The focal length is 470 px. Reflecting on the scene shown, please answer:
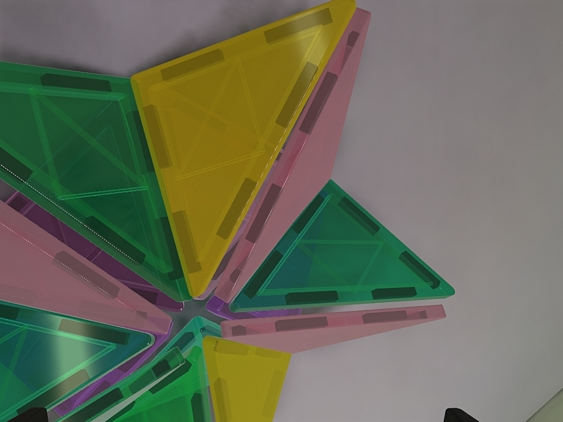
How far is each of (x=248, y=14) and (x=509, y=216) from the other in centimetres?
18.8

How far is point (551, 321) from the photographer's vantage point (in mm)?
326

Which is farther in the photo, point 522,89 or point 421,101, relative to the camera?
point 522,89

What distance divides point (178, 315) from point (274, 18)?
0.119 metres

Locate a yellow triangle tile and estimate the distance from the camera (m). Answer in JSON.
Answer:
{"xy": [241, 82], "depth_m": 0.139}

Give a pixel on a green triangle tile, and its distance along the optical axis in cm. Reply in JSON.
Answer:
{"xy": [104, 408], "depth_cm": 13.7}

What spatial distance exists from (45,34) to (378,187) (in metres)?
0.143

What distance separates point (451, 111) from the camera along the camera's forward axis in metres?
0.222

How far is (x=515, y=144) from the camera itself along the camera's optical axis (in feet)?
0.822

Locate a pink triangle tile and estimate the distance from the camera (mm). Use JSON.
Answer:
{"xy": [316, 127], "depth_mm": 147}

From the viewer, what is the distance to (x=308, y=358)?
23.1 cm

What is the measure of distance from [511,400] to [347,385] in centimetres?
16.0

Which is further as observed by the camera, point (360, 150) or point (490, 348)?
point (490, 348)

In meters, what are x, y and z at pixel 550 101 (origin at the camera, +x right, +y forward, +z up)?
(0.143, 0.252, 0.058)

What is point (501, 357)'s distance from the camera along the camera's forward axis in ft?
1.021

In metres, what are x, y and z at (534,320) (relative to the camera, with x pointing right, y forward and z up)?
(0.168, 0.315, -0.073)

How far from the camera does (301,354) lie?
228mm

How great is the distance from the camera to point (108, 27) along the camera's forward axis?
146 millimetres

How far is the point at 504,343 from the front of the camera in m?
0.308

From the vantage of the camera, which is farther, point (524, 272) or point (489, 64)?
point (524, 272)
